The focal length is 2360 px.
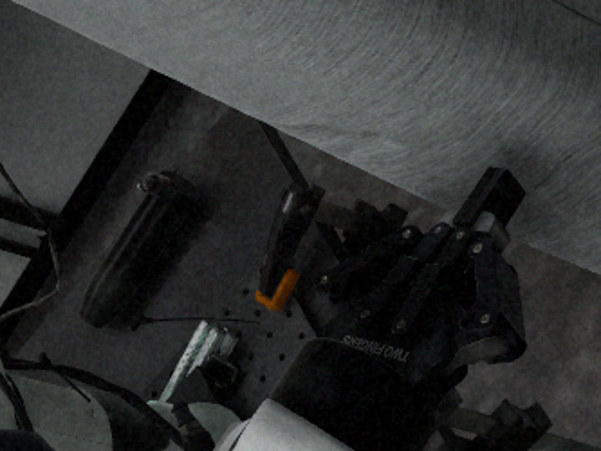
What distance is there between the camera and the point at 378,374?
1.091 meters

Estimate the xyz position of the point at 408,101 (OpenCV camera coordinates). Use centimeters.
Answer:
(5.2, -6.0, 114.4)

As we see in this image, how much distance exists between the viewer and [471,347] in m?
1.100

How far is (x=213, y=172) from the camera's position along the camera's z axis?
204.8 centimetres

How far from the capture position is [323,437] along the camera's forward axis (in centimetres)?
102.6

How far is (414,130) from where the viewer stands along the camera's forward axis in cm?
116.6

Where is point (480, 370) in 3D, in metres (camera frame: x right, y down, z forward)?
(0.223, 0.179, 2.913)

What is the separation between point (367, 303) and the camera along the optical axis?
114.1cm

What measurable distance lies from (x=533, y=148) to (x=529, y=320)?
169.0 centimetres

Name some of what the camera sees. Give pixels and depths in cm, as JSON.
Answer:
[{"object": "black cylinder", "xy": [107, 280], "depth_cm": 205.1}]

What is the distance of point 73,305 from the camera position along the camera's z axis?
2.133 meters

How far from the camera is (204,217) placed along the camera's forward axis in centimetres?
204.1
